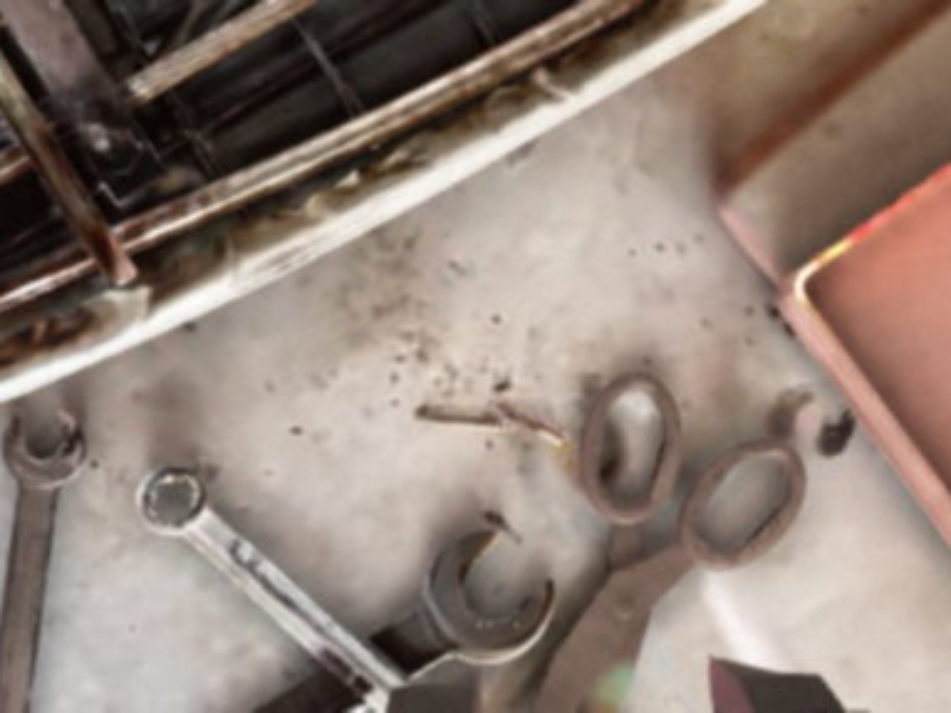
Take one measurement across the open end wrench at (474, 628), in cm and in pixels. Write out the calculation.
Actual span ~ 2.9 cm
Edges: (425, 584), (507, 658)
Span in the image = sqrt((507 - 425)**2 + (658 - 584)**2) = 110 px
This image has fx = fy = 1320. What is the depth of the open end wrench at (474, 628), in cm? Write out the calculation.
Distance = focal length * actual span / span in the image = 1320 * 2.9 / 110 = 34.8 cm
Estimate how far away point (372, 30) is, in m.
0.334
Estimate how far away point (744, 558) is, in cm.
35.4
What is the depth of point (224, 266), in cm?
32.1
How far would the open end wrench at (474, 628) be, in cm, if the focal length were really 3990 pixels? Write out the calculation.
Distance = focal length * actual span / span in the image = 3990 * 2.9 / 110 = 105.2 cm
